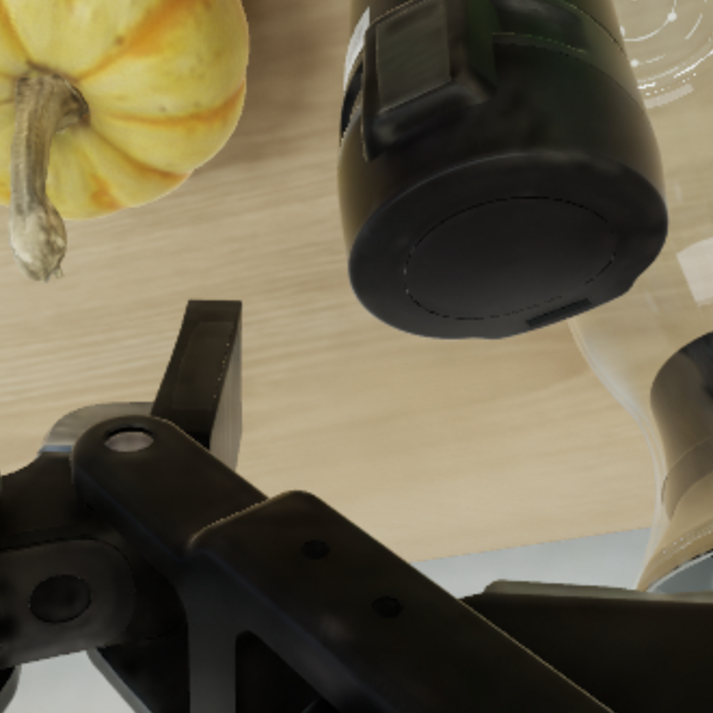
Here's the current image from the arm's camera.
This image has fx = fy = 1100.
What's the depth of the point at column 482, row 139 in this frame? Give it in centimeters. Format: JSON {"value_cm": 18.5}
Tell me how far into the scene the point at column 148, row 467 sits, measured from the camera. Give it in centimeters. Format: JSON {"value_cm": 10.7}
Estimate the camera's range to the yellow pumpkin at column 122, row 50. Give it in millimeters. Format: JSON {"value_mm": 350}
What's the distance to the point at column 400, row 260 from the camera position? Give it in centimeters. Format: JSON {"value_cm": 20.3}
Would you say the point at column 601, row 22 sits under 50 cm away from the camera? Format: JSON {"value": true}
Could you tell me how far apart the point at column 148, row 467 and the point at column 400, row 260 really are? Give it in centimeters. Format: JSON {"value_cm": 10.4}
